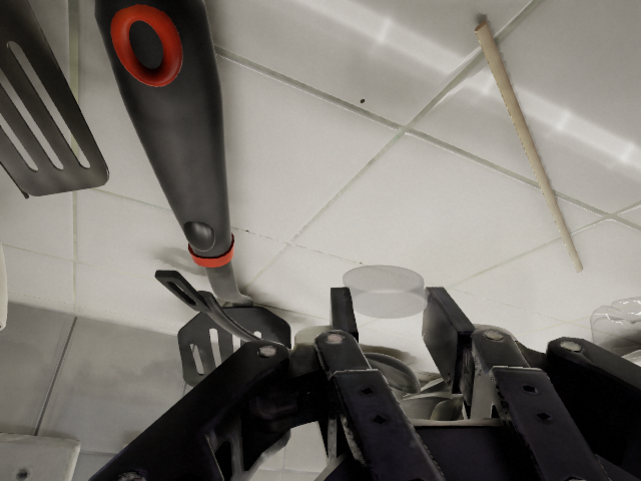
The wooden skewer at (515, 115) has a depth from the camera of 0.151 m.
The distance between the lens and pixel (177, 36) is 0.116 m.
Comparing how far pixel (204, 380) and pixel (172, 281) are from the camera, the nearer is pixel (204, 380).
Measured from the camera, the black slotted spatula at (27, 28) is 0.120 m away.
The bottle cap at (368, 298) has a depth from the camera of 0.162 m.
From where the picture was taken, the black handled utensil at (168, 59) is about 0.120 m away.
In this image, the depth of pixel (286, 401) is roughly 0.119 m.
